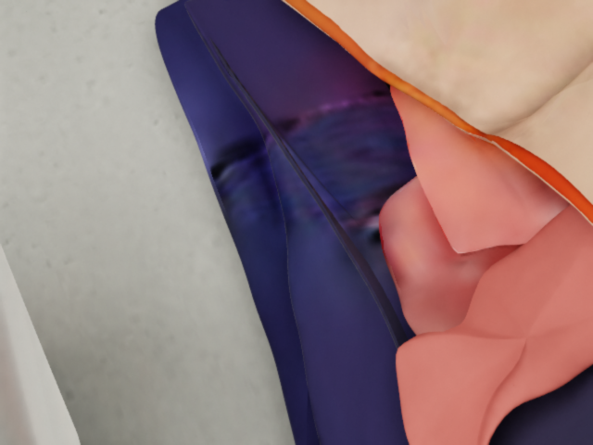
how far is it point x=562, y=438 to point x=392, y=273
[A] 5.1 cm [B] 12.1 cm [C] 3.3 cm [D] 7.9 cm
[D] 7.9 cm
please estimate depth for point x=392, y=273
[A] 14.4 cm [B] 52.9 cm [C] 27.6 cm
[B] 52.9 cm
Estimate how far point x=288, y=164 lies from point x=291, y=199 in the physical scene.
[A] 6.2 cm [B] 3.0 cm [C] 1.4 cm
[C] 1.4 cm
